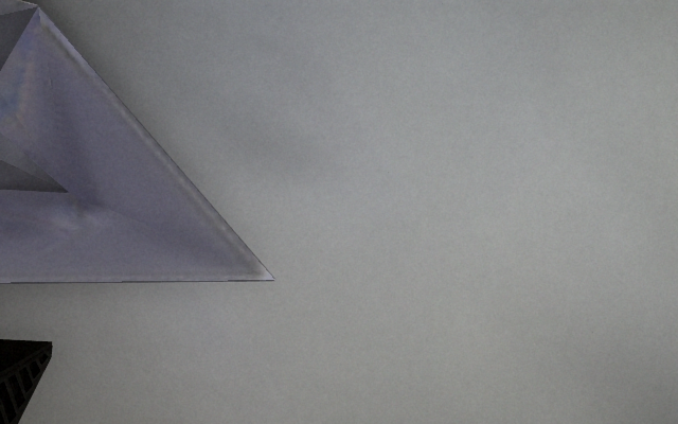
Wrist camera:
measured distance the surface at <78, 192> to the surface at <83, 106>	3.4 cm
direct distance the surface at <137, 246>–the surface at <150, 182>	2.1 cm
distance between the surface at <79, 186> and the surface at <34, 235>	3.0 cm
viewer distance to the surface at <79, 186>	22.5 cm
depth reading for the surface at <137, 246>	20.4 cm
the surface at <83, 106> distance from lens	20.7 cm
